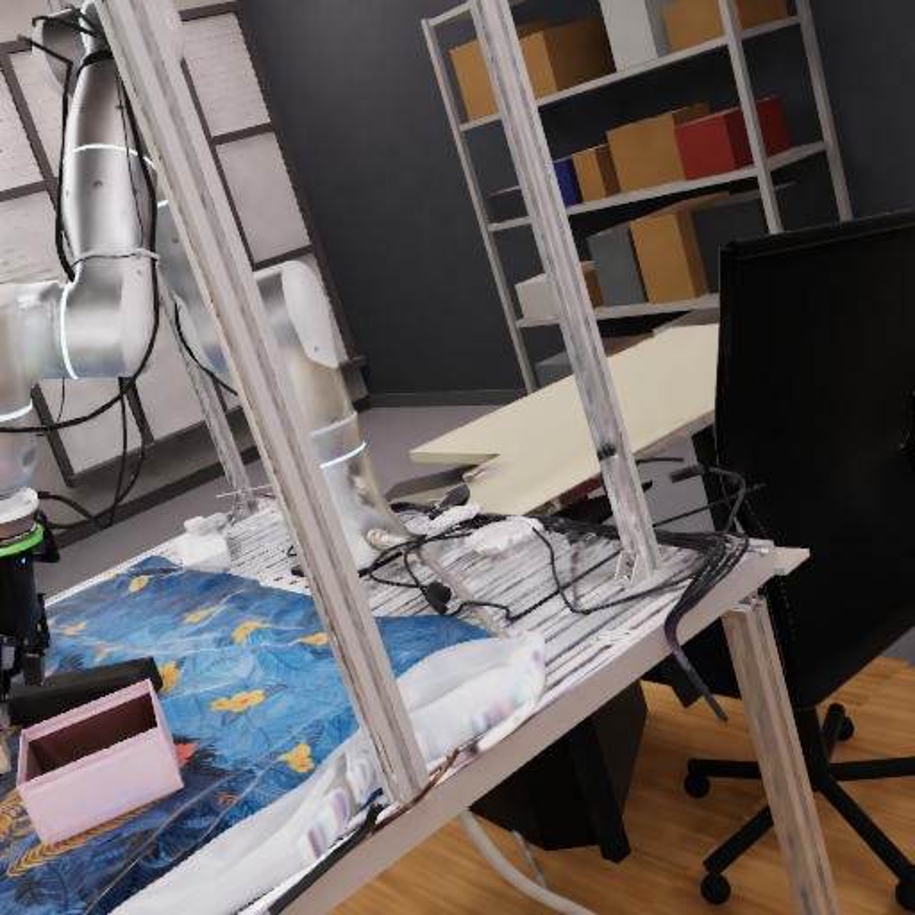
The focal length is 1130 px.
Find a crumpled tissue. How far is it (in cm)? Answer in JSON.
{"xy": [512, 529], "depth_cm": 151.8}
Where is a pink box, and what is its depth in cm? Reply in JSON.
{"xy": [115, 753], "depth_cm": 113.0}
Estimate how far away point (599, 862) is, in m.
2.066
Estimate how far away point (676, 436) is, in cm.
196.9
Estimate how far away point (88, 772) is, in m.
1.125
